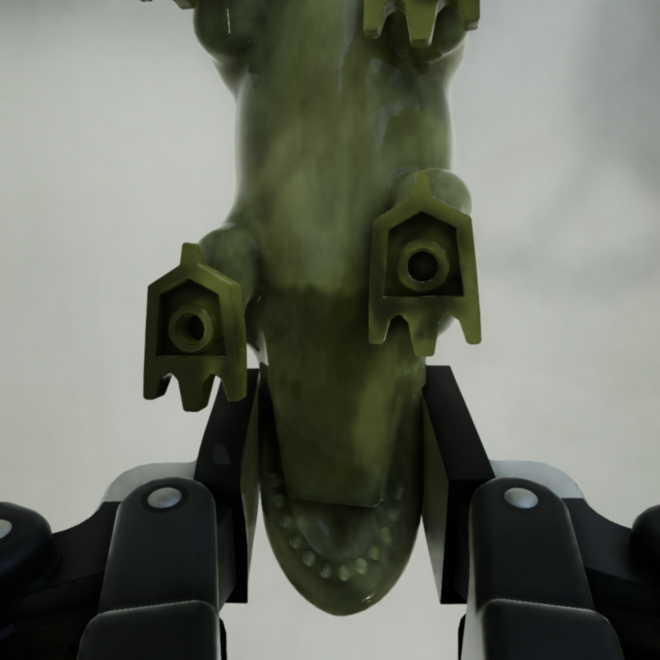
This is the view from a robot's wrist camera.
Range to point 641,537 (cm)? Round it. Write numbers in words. eight centimetres
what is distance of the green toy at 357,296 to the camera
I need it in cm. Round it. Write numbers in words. eleven centimetres
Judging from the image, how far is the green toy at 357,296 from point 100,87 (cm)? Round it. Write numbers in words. sixteen centimetres
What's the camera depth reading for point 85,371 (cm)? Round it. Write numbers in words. twenty-two centimetres
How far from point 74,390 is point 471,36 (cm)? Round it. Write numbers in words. eighteen centimetres
